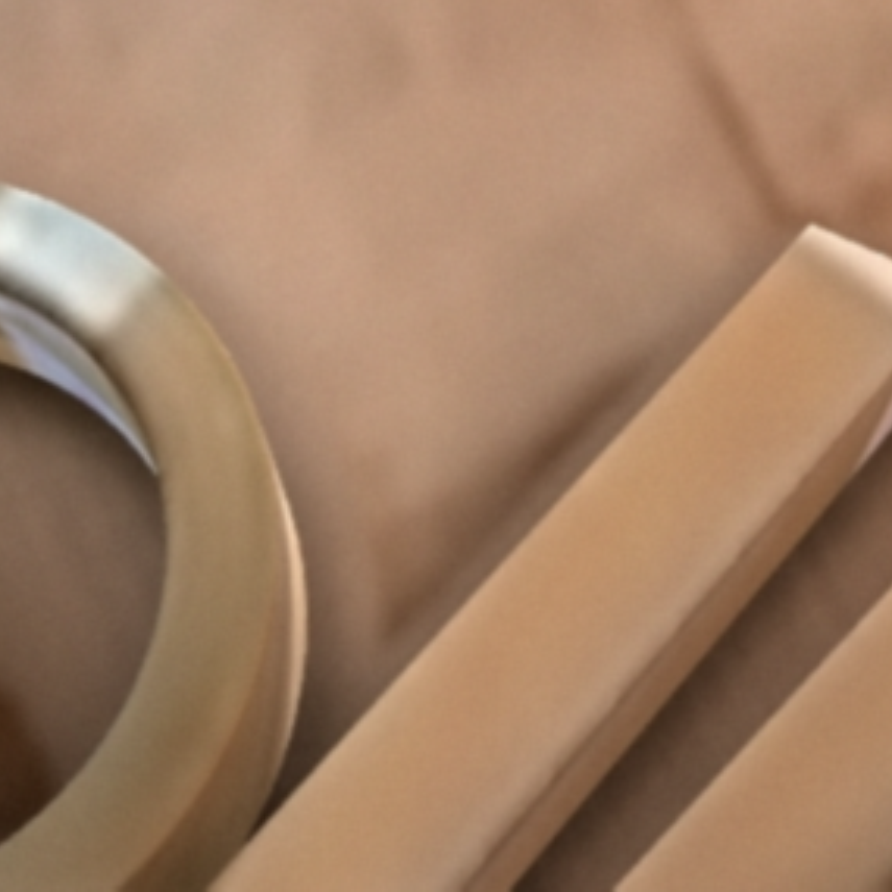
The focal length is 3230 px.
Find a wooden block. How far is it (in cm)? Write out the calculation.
Pixel: (486, 702)
Opposite edges: (526, 537), (682, 679)
Apparent span = √((682 − 526)² + (679 − 537)²) = 211 px
Real span ≈ 2.4 cm
Depth = focal length × real span ÷ apparent span = 3230 × 2.4 ÷ 211 = 36.7 cm
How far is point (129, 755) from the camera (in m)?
0.340
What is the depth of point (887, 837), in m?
0.334
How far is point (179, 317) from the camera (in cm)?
36.5
